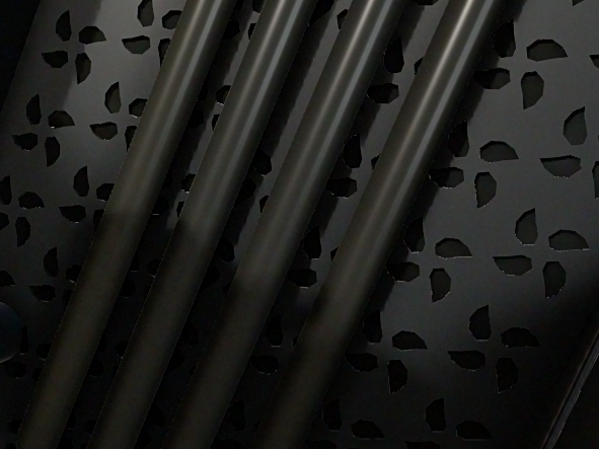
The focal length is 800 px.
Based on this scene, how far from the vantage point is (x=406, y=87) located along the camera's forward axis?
220mm

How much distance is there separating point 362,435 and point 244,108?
98 millimetres

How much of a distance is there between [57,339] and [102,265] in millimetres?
28

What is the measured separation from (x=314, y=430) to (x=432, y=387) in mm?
36

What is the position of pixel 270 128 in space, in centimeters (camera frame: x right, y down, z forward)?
(-0.9, -2.8, 23.0)

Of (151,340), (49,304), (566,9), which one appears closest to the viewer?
(566,9)

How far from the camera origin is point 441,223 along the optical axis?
0.220 m

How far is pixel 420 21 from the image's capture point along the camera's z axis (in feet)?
0.714

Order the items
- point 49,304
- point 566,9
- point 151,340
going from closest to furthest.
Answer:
point 566,9 → point 151,340 → point 49,304

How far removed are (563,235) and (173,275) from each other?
4.13 inches

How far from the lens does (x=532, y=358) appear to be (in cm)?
21.7

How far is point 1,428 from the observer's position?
10.26 inches

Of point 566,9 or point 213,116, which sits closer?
point 566,9

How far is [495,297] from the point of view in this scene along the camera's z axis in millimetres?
218

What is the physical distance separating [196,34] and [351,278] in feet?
0.260

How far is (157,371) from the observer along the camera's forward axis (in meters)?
0.233

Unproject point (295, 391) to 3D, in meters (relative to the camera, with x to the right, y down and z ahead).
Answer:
(-0.001, 0.045, 0.219)

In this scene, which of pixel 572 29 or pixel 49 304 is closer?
pixel 572 29

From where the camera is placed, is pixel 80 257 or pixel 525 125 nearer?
pixel 525 125

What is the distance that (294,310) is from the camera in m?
0.232

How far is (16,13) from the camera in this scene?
0.237 metres

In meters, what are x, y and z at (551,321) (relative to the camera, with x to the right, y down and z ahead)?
(0.065, 0.025, 0.215)

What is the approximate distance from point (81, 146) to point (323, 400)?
107 millimetres
